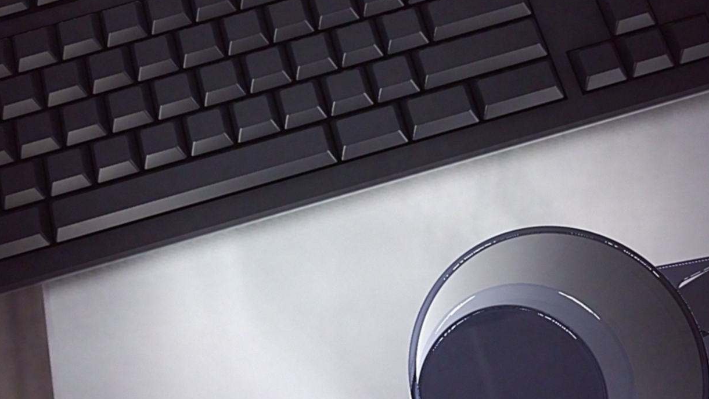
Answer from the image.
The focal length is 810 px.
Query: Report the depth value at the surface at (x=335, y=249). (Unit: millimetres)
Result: approx. 314 mm
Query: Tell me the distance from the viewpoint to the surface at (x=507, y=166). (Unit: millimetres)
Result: approx. 320 mm
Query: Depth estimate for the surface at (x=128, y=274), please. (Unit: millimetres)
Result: approx. 315 mm
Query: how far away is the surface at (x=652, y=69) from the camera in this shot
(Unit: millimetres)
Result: approx. 306 mm
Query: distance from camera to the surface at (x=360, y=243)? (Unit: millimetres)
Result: approx. 314 mm
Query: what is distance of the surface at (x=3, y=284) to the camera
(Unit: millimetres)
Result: approx. 302 mm
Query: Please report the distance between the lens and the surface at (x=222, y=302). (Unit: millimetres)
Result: approx. 309 mm
